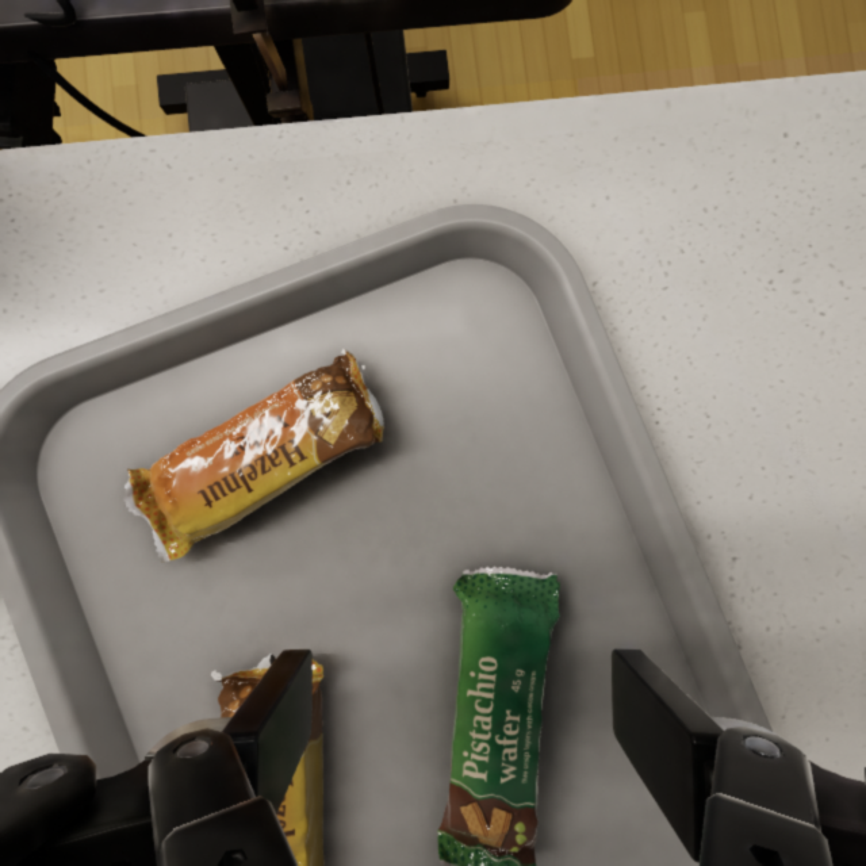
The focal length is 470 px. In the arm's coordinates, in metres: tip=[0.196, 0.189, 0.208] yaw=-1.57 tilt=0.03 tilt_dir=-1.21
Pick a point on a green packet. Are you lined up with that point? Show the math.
Green packet: pixel (467, 832)
Where the gripper would land: (441, 571)
Error right in the picture ≈ 0.010 m
Error up in the picture ≈ -0.106 m
Picture right, in the arm's axes = (cos(yaw), sin(yaw)) = (cos(-1.57), sin(-1.57)) = (0.001, -1.000)
Picture up, in the arm's axes = (-sin(yaw), cos(yaw)) = (1.000, 0.001)
Move = error right × picture right + error up × picture up = 0.010 × (0.001, -1.000) + (-0.106) × (1.000, 0.001) = (-0.106, -0.010) m
Goal = tip + move = (0.196, 0.189) + (-0.106, -0.010) = (0.090, 0.179) m
Length of the move = √((-0.106)² + (-0.010)²) = 0.106 m
Lined up (within 0.02 m)? 0.106 ≥ 0.02, so no
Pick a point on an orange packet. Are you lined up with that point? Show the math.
Orange packet: pixel (225, 479)
Where the gripper would land: (441, 571)
Error right in the picture ≈ -0.096 m
Error up in the picture ≈ 0.048 m
Picture right, in the arm's axes = (cos(yaw), sin(yaw)) = (cos(-1.57), sin(-1.57)) = (0.001, -1.000)
Picture up, in the arm's axes = (-sin(yaw), cos(yaw)) = (1.000, 0.001)
Move = error right × picture right + error up × picture up = -0.096 × (0.001, -1.000) + 0.048 × (1.000, 0.001) = (0.048, 0.096) m
Goal = tip + move = (0.196, 0.189) + (0.048, 0.096) = (0.244, 0.285) m
Length of the move = √(0.048² + 0.096²) = 0.107 m
Lined up (within 0.02 m)? 0.107 ≥ 0.02, so no
